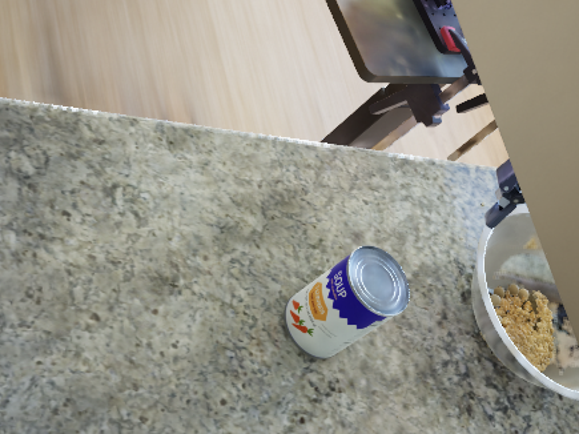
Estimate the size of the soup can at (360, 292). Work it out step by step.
True size ≈ 13.4 cm
Opposite edges: (290, 339), (400, 266)
Apparent size = √((400 − 290)² + (339 − 266)²) = 132 px
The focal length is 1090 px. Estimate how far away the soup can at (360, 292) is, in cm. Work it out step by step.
Distance = focal length × true size / apparent size = 1090 × 13.4 / 132 = 110.7 cm
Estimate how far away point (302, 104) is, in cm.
267.9
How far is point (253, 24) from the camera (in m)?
2.726
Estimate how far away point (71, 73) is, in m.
2.304
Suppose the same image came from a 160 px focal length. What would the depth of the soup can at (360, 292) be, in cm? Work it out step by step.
Distance = focal length × true size / apparent size = 160 × 13.4 / 132 = 16.2 cm
